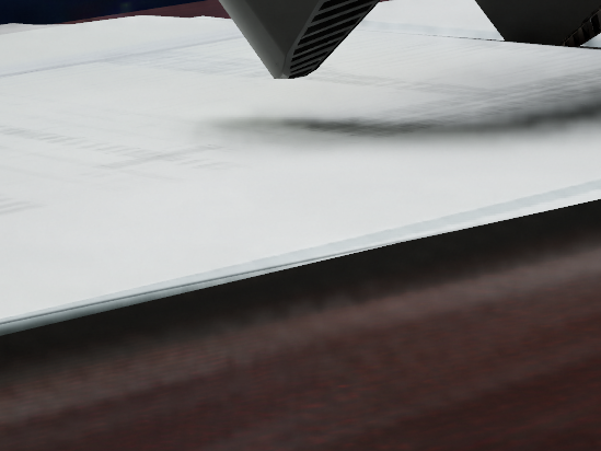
Q1. Distance of point (x=422, y=141) from camera < 20 cm? Answer yes or no.
A1. no

Q2. Report the point-to-point distance between point (x=519, y=82) and point (x=234, y=423). Reply in plain English.
A2. Estimated: 19.3 cm.

Q3. Need depth of point (x=526, y=425) from the camera. Reply in plain English.
A3. 22.3 cm.

Q4. Please tell me whether point (x=443, y=330) or point (x=519, y=82) is farther from the camera. Reply in plain English.
A4. Point (x=519, y=82), it's more distant.

